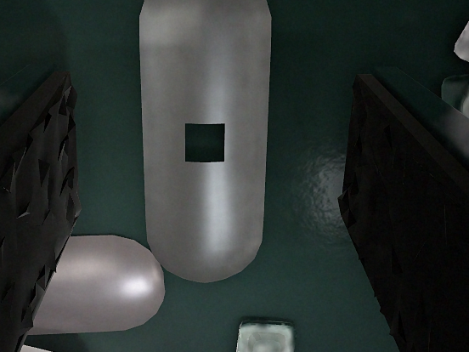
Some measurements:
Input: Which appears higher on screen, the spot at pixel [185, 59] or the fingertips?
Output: the spot at pixel [185, 59]
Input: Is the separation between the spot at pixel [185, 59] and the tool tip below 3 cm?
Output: yes
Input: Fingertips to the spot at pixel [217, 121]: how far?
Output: about 0.7 cm
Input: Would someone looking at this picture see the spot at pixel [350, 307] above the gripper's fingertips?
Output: no
